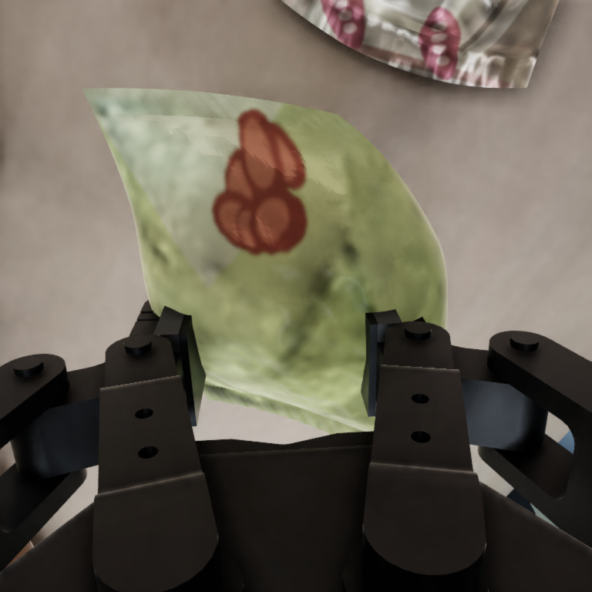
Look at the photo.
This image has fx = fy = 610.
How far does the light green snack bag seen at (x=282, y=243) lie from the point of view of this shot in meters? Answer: The distance between the lens and the light green snack bag seen at (x=282, y=243) is 0.122 metres.
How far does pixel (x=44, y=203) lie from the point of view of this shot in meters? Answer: The distance between the lens and pixel (x=44, y=203) is 0.213 metres.
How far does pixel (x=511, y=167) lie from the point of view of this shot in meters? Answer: The distance between the lens and pixel (x=511, y=167) is 0.213 metres.
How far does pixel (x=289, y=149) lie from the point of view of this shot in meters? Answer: The distance between the lens and pixel (x=289, y=149) is 0.127 metres.
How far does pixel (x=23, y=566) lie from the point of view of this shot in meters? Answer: The distance between the lens and pixel (x=23, y=566) is 0.068 metres.
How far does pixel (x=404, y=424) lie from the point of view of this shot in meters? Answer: The distance between the lens and pixel (x=404, y=424) is 0.080 metres.
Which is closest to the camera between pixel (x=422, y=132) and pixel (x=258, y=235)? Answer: Weighing pixel (x=422, y=132) against pixel (x=258, y=235) for camera distance, the nearer is pixel (x=258, y=235).
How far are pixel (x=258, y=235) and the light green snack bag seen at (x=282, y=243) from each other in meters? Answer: The light green snack bag seen at (x=282, y=243) lies at a distance from pixel (x=258, y=235) of about 0.005 metres.
